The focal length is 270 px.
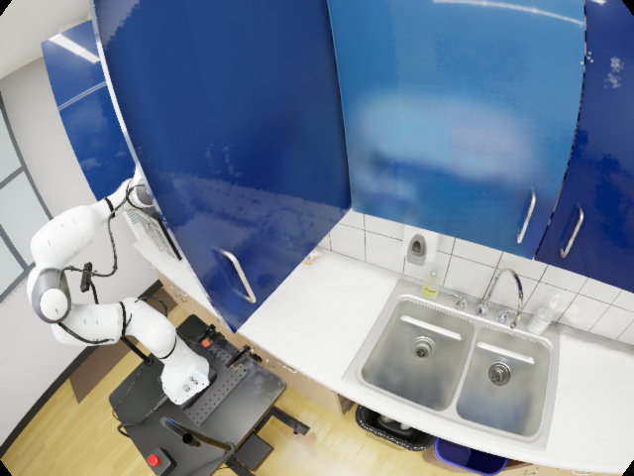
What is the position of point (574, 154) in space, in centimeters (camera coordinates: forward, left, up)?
(28.4, -43.4, 14.1)

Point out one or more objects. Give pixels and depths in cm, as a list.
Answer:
- dispenser (420,252): 94.3 cm
- tap spout (488,296): 88.8 cm
- dish soap bottle (428,286): 103.5 cm
- clear pump soap bottle (541,320): 75.4 cm

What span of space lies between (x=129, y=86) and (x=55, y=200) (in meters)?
2.373

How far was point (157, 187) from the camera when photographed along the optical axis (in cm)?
25.7

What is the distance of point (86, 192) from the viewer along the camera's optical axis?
1.696m

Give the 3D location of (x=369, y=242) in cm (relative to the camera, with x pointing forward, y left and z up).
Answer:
(122.0, -24.6, -2.1)

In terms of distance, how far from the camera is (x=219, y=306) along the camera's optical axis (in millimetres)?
385

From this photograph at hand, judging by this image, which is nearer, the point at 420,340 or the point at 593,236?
the point at 593,236

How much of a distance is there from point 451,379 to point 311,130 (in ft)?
3.376

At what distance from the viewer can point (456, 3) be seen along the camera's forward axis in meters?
0.260

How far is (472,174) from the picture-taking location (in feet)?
1.420

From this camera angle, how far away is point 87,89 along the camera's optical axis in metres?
0.630

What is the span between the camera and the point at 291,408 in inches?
59.82

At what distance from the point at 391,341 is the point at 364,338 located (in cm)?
17.9

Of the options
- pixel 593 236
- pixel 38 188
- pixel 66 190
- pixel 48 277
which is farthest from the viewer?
pixel 66 190

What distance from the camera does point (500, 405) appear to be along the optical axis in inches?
28.92

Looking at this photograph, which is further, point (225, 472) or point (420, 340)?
point (225, 472)

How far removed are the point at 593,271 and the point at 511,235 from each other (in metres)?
0.230
